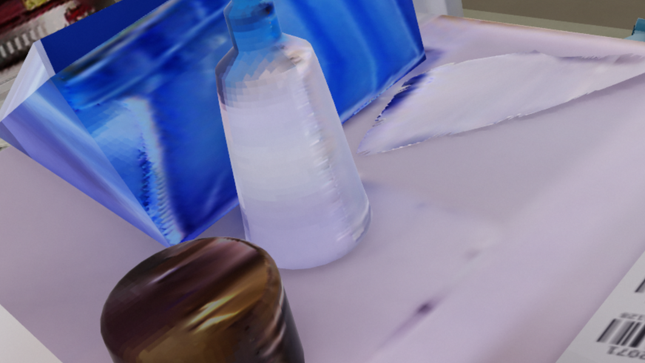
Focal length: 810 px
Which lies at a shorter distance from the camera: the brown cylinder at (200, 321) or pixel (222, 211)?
brown cylinder at (200, 321)
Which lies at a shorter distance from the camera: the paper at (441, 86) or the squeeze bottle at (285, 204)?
squeeze bottle
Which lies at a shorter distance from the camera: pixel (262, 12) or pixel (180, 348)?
pixel (180, 348)
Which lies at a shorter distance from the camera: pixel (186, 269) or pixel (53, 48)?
pixel (186, 269)
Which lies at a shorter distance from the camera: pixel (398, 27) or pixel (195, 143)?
pixel (195, 143)
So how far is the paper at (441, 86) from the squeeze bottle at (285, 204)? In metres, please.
0.173
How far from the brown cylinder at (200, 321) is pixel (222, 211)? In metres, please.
0.146
